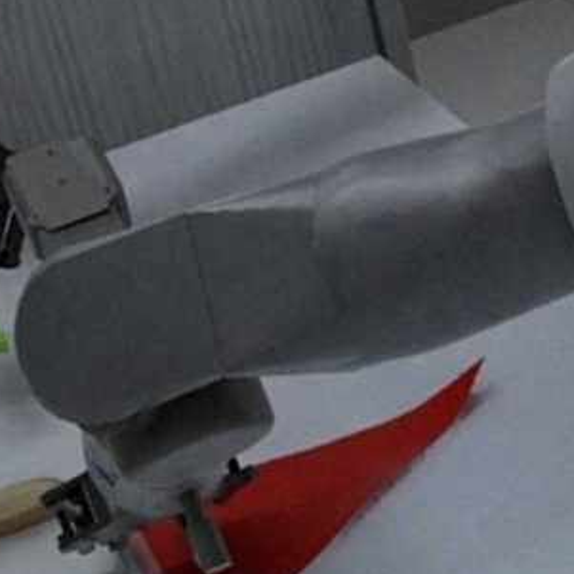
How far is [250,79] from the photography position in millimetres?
1604

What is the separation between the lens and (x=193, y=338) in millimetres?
780

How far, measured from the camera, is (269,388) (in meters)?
1.198

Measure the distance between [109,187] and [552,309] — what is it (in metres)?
0.305

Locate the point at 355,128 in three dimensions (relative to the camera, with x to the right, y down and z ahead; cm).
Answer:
(4.0, -9.2, 144.8)

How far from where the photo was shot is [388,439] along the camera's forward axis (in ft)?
3.698

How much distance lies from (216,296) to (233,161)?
2.206ft

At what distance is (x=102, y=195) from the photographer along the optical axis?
38.30 inches

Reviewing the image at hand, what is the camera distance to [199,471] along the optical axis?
2.924 ft

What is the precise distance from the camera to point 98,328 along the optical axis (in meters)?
0.795

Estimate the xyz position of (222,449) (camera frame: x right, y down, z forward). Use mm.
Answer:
(-22, 55, 837)

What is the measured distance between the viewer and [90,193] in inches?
38.37

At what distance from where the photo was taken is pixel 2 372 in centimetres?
127.9

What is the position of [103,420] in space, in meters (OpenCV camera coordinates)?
(-0.059, 0.043, 0.798)
